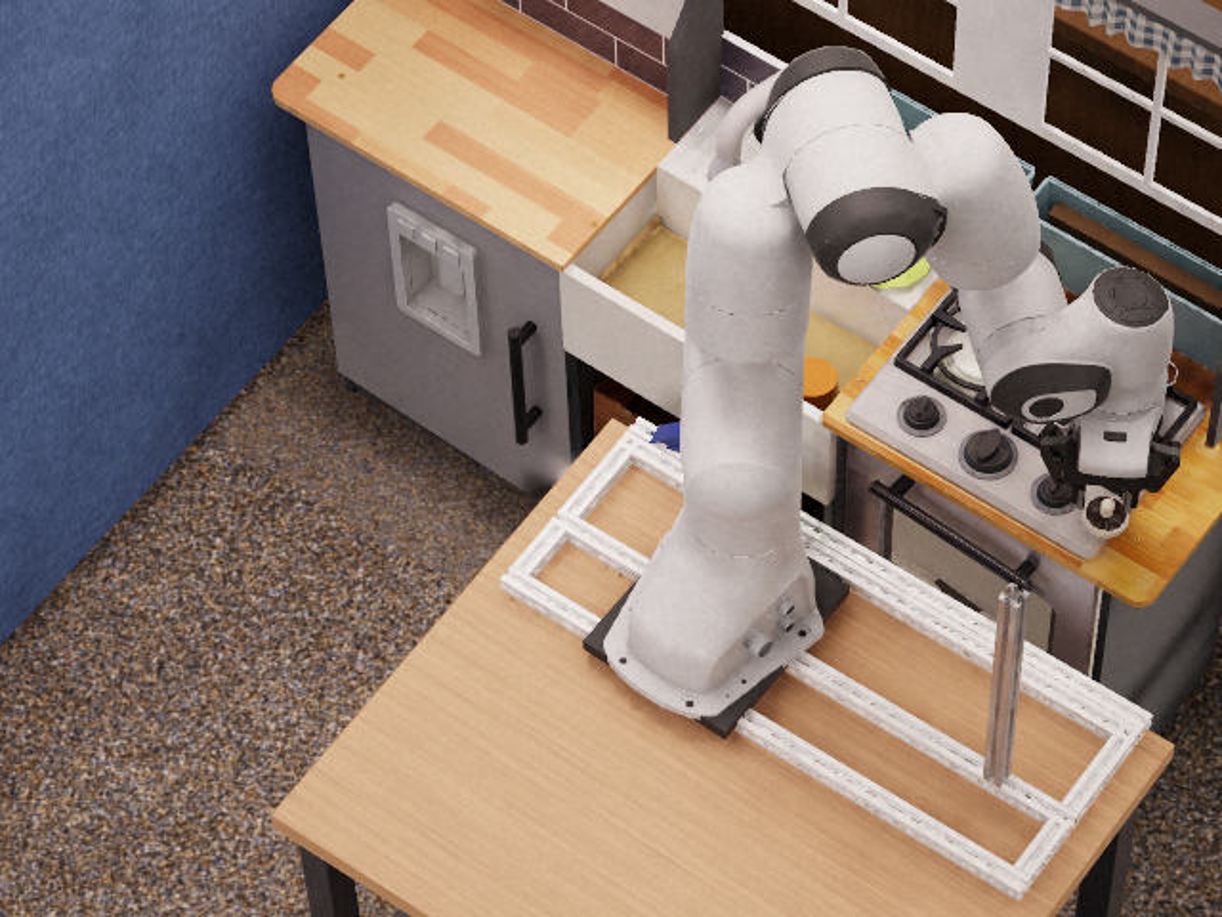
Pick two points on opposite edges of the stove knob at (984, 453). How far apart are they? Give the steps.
Physical span ≈ 4.8 cm
Edge pixels: (964, 460), (1009, 445)
Span in the image = √((1009 - 964)² + (460 - 445)²) = 47 px
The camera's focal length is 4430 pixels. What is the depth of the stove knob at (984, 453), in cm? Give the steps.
Depth = focal length × physical span / span in the image = 4430 × 4.8 / 47 = 452.4 cm
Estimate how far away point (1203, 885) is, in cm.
472.3
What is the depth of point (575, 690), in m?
4.261
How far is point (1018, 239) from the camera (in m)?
3.826
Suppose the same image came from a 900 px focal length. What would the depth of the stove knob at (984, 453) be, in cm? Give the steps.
Depth = focal length × physical span / span in the image = 900 × 4.8 / 47 = 91.9 cm
